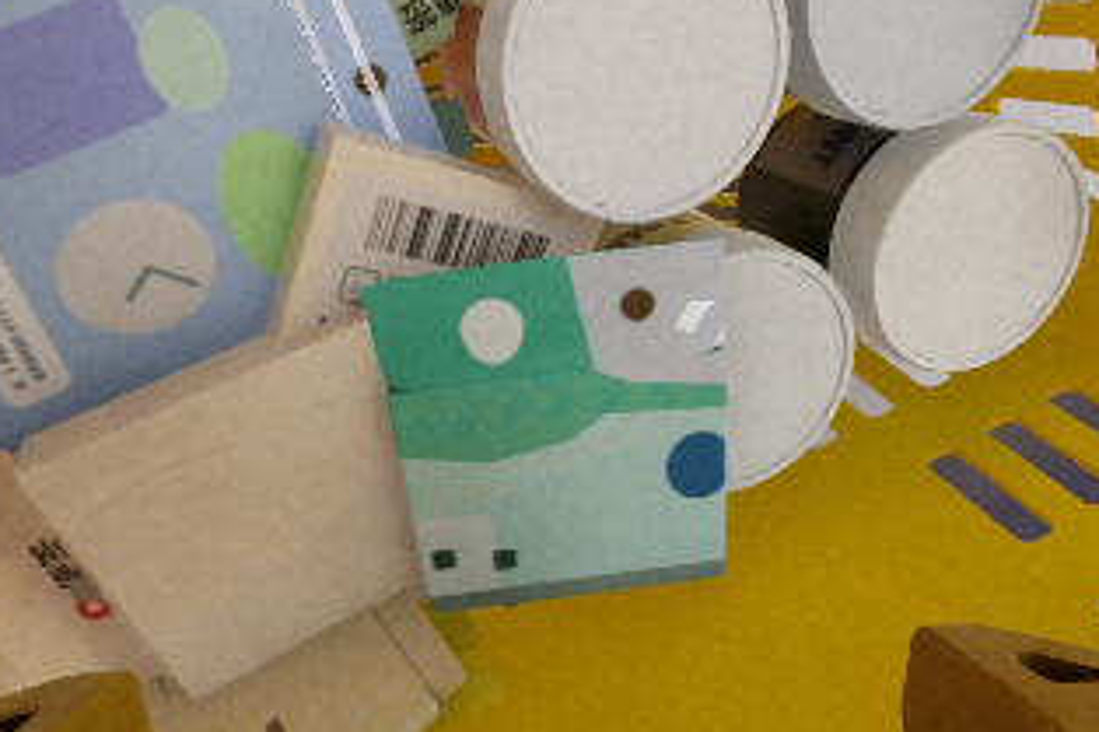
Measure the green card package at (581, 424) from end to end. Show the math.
Actual span ≈ 6.2 cm
Edge pixels: (396, 447), (727, 406)
Apparent span = √((727 − 396)² + (447 − 406)²) = 334 px
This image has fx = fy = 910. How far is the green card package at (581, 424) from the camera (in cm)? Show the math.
Distance = focal length × actual span ÷ apparent span = 910 × 6.2 ÷ 334 = 16.9 cm
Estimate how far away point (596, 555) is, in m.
0.184
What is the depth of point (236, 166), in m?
0.166
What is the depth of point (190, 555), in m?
0.172
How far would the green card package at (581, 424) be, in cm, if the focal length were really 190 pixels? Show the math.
Distance = focal length × actual span ÷ apparent span = 190 × 6.2 ÷ 334 = 3.5 cm
